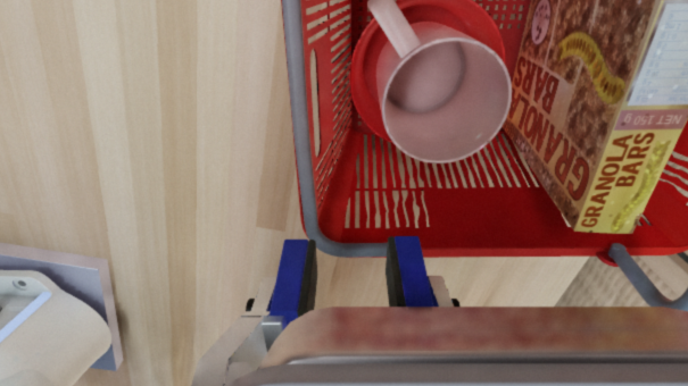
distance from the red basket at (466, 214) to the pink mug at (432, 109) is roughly 10.6 centimeters
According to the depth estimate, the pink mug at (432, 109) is 32.7 centimeters from the camera.
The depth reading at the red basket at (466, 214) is 27.3 centimeters.
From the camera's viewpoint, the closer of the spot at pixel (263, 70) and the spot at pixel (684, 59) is the spot at pixel (684, 59).
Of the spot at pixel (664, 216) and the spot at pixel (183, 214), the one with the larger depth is the spot at pixel (183, 214).
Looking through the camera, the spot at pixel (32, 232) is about 42.5 centimeters away.
